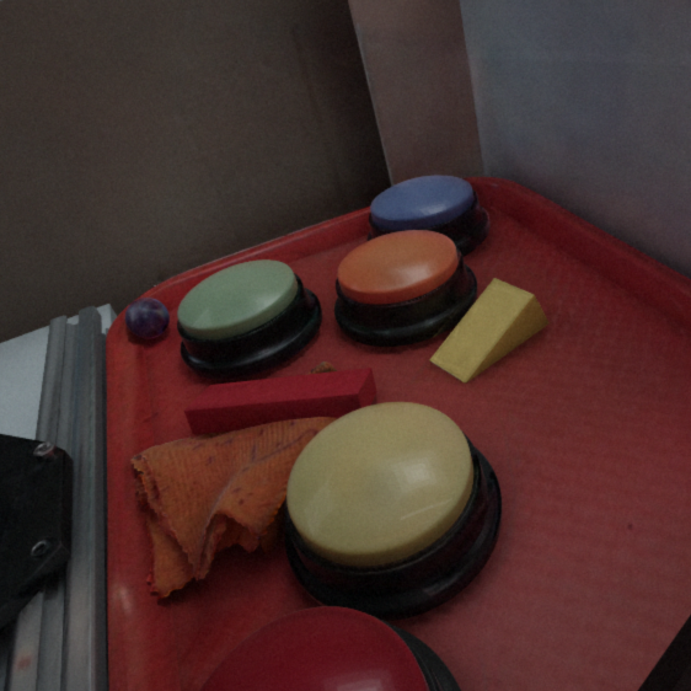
> Between the light green button at (239,299) and the red block at (287,400), what's closest to the camera?
red block
> Along its longest axis, how long is the yellow wedge block at (492,337) (centimetres)? Leave out the unit.
5.8
> I'm about to grab the yellow wedge block at (492,337). How wide is it (centimetres)? Leave out the unit.
3.2
> The light green button at (239,299) — how wide is it in reality (centimetres)? Leave out the unit.
8.4
